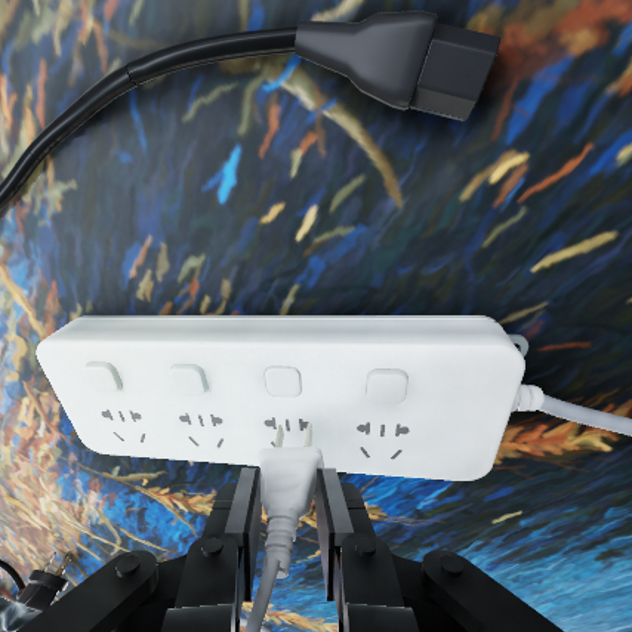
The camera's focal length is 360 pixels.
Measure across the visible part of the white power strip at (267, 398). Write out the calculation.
Actual span ≈ 22.2 cm
Opposite edges: (59, 398), (544, 398)
Span in the image = 544 - 59 = 485 px
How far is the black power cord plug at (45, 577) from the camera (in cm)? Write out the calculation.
Actual span ≈ 3.2 cm
Opposite edges: (33, 569), (63, 590)
Span in the image = sqrt((63 - 33)^2 + (590 - 569)^2) = 37 px
Distance = focal length * actual span / span in the image = 360 * 3.2 / 37 = 31.1 cm
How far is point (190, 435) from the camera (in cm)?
17.8
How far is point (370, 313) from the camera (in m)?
0.158
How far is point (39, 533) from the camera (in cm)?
32.6
